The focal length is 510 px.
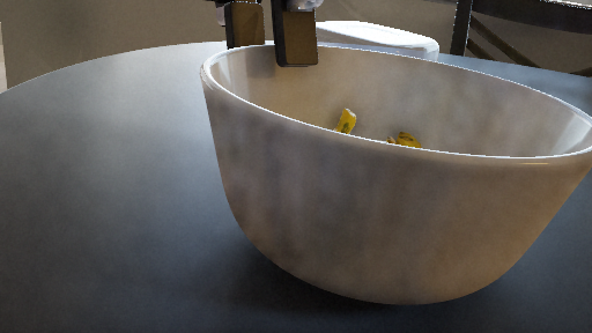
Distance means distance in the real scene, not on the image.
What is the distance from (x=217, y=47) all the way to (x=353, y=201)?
546mm

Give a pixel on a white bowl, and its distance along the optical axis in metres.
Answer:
[342,215], 0.155 metres

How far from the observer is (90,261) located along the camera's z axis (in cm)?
20.1

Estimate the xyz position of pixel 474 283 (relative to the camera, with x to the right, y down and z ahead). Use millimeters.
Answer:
(62, 41, 177)

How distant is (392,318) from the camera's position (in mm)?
194

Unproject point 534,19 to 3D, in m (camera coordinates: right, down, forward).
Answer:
(0.488, -0.301, 1.036)

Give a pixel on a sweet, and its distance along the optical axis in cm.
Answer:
(346, 126), 26.4 cm

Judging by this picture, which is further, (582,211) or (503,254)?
(582,211)

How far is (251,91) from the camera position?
0.25 meters

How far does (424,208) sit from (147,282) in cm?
11.0

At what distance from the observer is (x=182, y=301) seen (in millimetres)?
187

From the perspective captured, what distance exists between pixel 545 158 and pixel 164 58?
1.574 ft

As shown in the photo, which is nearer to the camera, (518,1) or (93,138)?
(93,138)

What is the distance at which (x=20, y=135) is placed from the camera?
12.07 inches

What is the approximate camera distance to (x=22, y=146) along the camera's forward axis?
293mm

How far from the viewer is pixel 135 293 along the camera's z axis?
0.615 ft

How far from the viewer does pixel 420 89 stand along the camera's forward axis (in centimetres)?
28.1

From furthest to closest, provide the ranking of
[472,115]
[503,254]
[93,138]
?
[93,138] > [472,115] > [503,254]

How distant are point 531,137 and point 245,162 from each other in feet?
0.46
